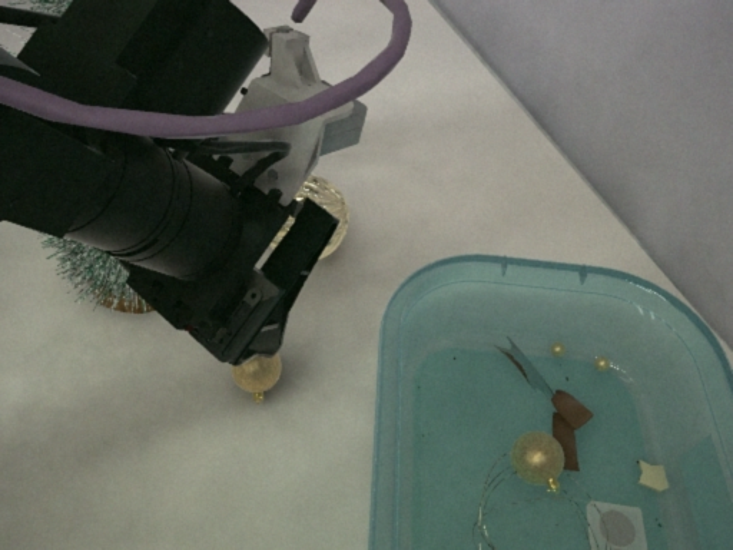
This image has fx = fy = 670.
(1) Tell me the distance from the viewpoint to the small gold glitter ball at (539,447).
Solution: 480 mm
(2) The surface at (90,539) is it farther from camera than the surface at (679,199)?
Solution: No
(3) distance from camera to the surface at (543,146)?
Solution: 775 mm
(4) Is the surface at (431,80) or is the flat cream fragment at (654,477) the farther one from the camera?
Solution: The surface at (431,80)
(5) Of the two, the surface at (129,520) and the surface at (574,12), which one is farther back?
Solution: The surface at (574,12)
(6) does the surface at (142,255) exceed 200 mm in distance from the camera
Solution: Yes
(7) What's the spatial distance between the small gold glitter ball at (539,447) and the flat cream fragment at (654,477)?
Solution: 106 mm
